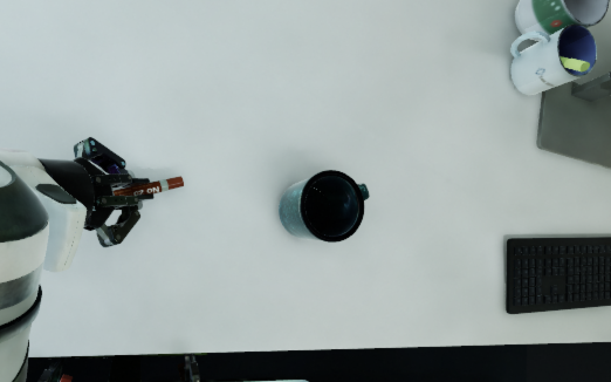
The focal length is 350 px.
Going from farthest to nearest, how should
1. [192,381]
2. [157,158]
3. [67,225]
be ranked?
[157,158], [192,381], [67,225]

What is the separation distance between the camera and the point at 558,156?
0.913 m

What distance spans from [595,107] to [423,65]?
18.00 inches

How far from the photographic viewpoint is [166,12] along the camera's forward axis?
0.550 m

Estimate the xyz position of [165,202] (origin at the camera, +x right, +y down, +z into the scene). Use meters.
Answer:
(-0.223, 0.021, 0.507)

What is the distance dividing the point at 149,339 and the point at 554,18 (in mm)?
937

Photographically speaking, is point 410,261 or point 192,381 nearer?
point 192,381

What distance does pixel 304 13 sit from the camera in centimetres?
66.5

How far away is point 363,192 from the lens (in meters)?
0.571

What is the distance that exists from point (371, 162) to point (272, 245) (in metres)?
0.245

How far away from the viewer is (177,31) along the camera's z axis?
1.817 ft

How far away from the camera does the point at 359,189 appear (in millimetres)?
554

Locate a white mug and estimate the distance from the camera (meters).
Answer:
[529, 72], 0.834 meters

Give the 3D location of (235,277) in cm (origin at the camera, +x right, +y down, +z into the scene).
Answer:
(-12.1, 14.4, 54.2)

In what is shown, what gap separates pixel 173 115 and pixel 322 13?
33.1 centimetres

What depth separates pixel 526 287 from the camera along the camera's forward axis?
2.629 feet

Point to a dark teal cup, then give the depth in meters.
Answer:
(333, 209), 0.617 meters

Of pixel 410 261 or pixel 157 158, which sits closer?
pixel 157 158

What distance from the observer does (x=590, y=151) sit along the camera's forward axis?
944 mm

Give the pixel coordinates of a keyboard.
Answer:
(609, 265)
